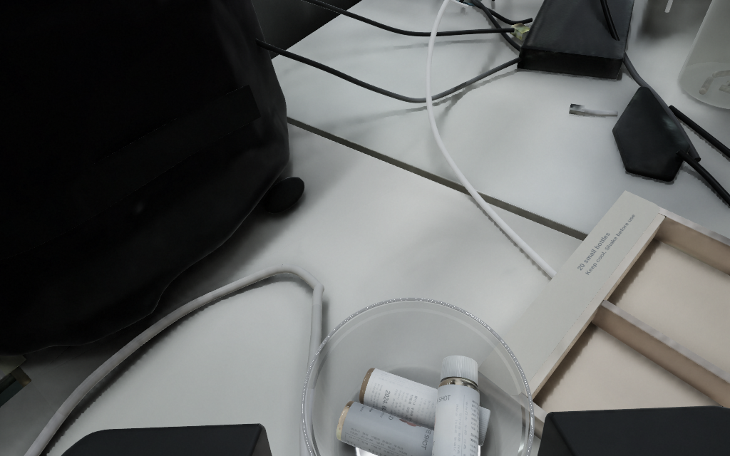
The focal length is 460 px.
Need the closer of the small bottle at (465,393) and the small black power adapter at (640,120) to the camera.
small bottle
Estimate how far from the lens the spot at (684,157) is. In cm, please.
41.4
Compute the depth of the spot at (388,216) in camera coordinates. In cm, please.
41.2
